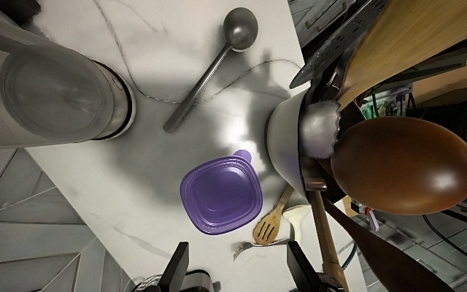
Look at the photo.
To get the tool pointing straight at the grey metallic utensil near (245, 30), which way do I go and by how much?
(A) 22 mm right and 329 mm down
(B) 22 mm left and 329 mm up
(C) 22 mm left and 329 mm down
(D) 22 mm right and 329 mm up
Answer: (D) 22 mm right and 329 mm up
Follow the gripper's pointing line: does it get within 16 mm of the purple lid?
(A) No
(B) Yes
Answer: (A) No
What lateral offset separates the metal utensil pot near (279, 124) from the gripper's fingertips?
(A) 80 mm right
(B) 80 mm left
Answer: (A) 80 mm right
Could you work out how far sideways the hand has to go to line up with the dark wooden utensil near (384, 265)?
(A) 185 mm right
(B) 185 mm left
Answer: (A) 185 mm right
